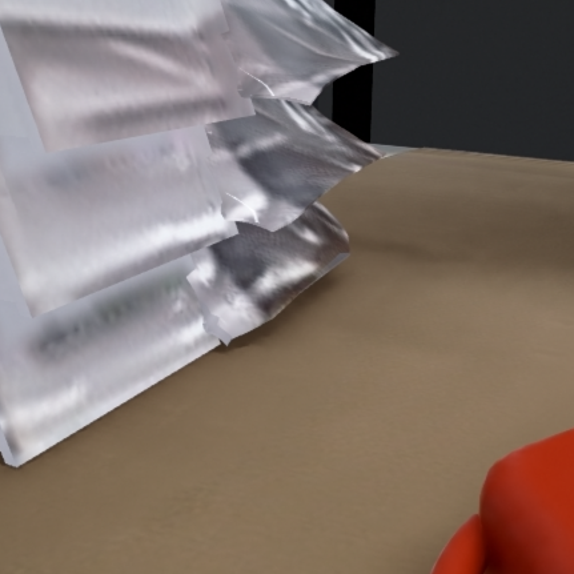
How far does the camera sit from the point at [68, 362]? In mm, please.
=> 143
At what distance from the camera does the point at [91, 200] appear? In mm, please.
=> 140
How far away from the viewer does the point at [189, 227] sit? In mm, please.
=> 161
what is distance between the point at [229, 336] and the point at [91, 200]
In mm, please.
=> 49
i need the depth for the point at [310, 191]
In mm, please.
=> 180
